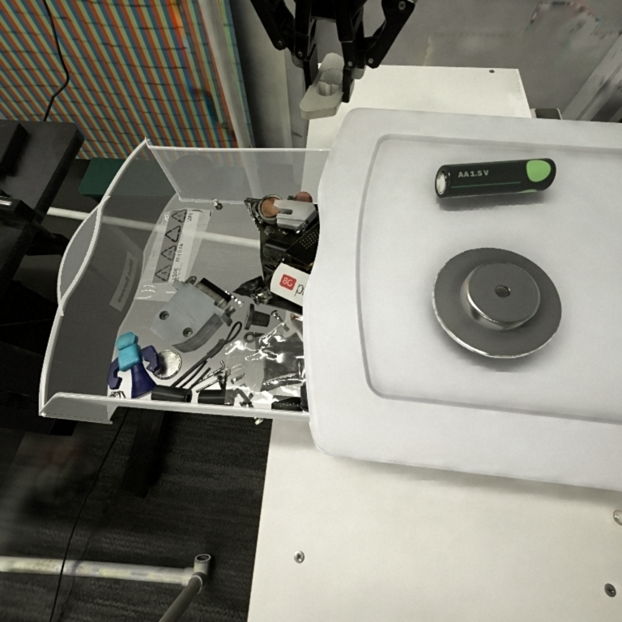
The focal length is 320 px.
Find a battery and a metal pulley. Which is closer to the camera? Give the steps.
Battery: pixel (474, 183), depth: about 14.0 cm
Metal pulley: pixel (485, 309), depth: about 11.0 cm
Depths: 11.0 < 14.0
Closer: metal pulley
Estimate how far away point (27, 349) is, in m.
0.527
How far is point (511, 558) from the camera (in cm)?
23.7
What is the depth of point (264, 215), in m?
0.215
